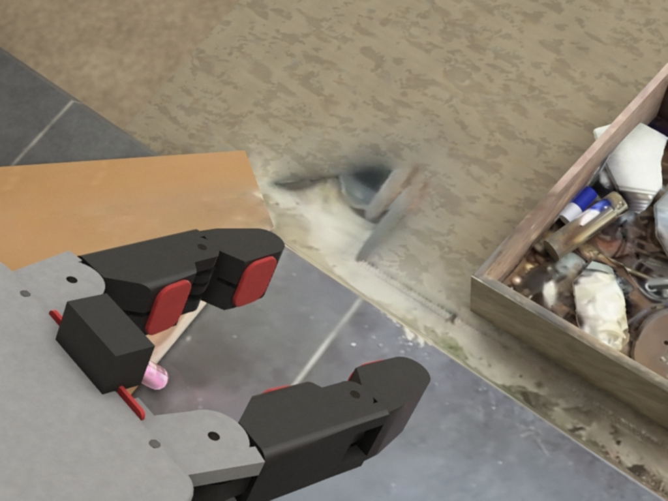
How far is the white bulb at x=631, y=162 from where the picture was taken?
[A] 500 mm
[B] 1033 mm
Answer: [B]
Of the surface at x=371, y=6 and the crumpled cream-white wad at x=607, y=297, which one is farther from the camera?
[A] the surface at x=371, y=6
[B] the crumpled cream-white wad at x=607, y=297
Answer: [A]
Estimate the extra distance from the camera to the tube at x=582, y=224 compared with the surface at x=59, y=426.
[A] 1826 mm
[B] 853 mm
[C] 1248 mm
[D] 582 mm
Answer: [D]
